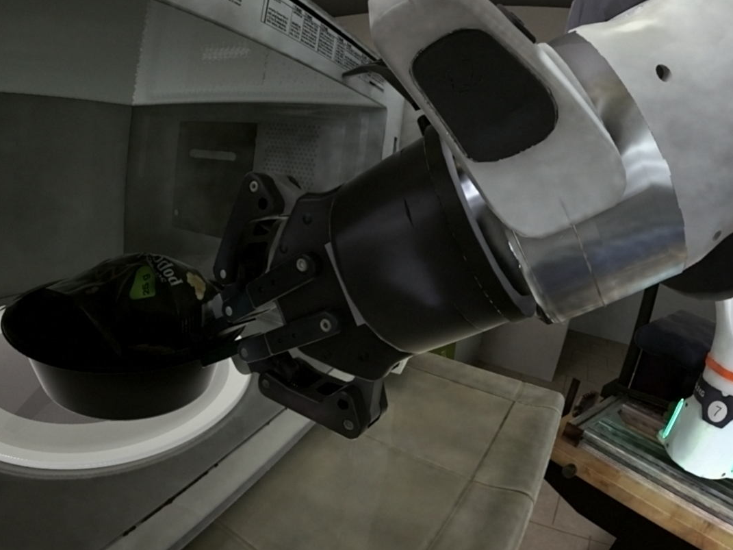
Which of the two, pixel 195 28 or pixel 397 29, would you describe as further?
pixel 195 28

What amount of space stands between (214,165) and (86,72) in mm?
191

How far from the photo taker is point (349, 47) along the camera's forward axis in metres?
0.24

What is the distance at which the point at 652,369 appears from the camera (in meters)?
0.75

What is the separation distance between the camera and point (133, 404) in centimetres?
20.9

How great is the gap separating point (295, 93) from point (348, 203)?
8.18 inches

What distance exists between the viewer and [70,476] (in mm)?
164

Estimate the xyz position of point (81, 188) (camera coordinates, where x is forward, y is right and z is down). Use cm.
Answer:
(40.3, -33.3, -9.8)

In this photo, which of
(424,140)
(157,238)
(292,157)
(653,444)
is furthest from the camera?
(653,444)

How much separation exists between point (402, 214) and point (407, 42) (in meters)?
0.06

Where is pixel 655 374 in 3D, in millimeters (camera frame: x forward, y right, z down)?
(739, 622, 219)

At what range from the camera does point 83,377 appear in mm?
188

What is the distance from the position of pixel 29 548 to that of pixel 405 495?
23.9cm

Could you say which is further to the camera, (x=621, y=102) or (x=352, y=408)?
(x=352, y=408)

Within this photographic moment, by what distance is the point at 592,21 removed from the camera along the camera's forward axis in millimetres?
131

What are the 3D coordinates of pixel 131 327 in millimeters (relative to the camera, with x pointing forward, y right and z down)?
(222, -140, 33)

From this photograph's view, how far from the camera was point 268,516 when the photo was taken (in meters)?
0.23

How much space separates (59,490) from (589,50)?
0.28 m

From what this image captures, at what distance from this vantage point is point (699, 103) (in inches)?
2.92

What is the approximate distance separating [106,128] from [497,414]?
547 mm

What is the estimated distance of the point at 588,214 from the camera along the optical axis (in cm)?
9.0

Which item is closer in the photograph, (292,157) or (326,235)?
(326,235)

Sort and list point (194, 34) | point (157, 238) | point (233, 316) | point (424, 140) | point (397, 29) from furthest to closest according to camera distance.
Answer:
point (157, 238)
point (233, 316)
point (194, 34)
point (424, 140)
point (397, 29)
